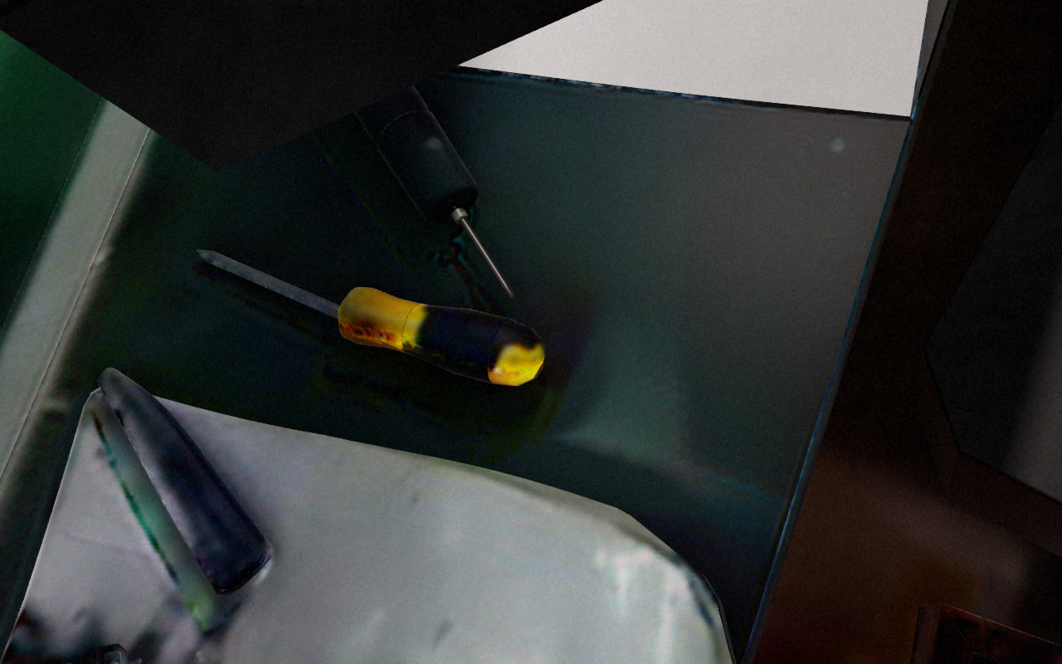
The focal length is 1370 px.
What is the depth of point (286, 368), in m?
0.655
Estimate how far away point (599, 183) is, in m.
0.643
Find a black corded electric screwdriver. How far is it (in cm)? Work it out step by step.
Location: (427, 148)
Opposite edges: (422, 216), (472, 179)
Span in pixels = sqrt((472 - 422)**2 + (216 - 179)**2) = 62 px
Actual span ~ 2.9 cm
Distance from the camera = focal length * actual span / span in pixels = 1370 * 2.9 / 62 = 64.1 cm
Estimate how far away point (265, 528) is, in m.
0.600
